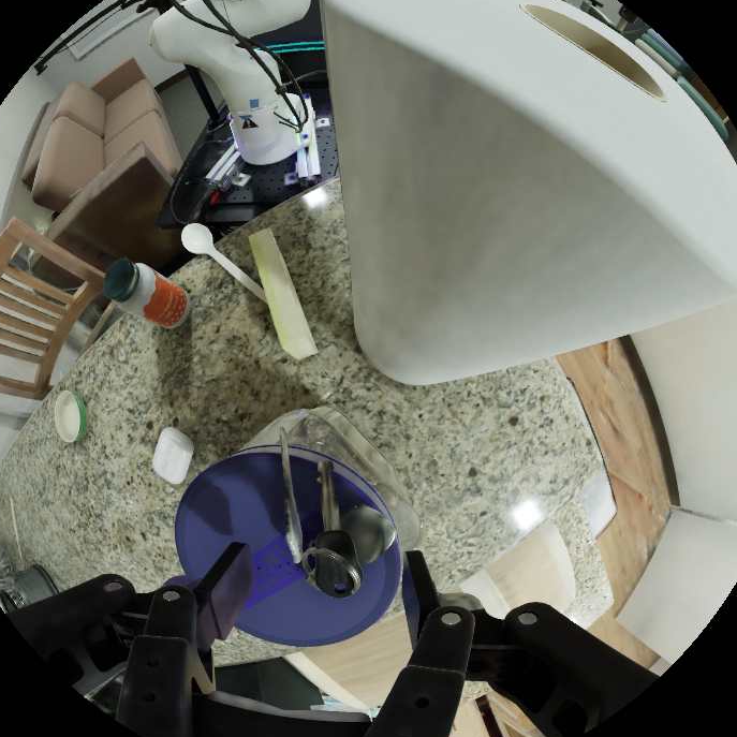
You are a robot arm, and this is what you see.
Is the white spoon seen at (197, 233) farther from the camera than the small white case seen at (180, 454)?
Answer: yes
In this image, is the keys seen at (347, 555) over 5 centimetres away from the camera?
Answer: yes
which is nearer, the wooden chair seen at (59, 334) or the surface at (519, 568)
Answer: The surface at (519, 568) sits closer.
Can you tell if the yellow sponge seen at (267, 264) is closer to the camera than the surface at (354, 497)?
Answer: no
